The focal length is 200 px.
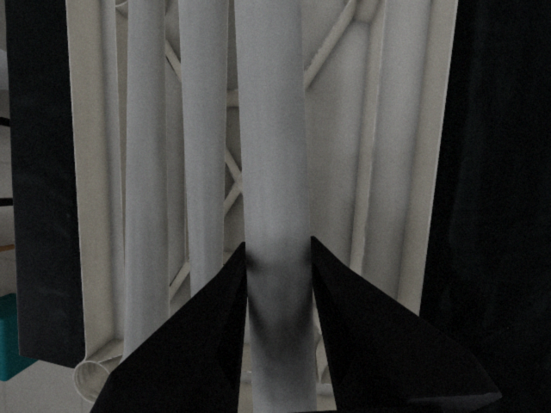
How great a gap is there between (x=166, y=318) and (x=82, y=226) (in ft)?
0.49

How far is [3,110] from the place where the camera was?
113.3 centimetres

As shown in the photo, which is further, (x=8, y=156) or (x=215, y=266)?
(x=8, y=156)

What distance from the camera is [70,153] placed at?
10.38 inches

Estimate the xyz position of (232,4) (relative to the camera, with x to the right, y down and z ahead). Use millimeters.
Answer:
(-49, -227, 220)

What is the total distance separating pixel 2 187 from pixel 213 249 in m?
1.89

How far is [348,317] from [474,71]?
0.28 meters

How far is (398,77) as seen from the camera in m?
0.21

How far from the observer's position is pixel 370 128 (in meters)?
0.19

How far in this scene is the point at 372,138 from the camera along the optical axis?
18.2 cm

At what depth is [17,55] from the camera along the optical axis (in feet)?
0.85

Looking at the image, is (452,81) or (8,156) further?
(8,156)

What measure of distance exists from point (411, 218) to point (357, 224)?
0.188ft

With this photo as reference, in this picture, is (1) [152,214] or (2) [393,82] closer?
(1) [152,214]

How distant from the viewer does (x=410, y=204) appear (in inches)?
8.38

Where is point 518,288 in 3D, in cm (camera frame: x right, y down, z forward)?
(26.5, 9.0, 21.3)

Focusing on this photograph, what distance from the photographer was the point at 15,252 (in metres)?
0.29
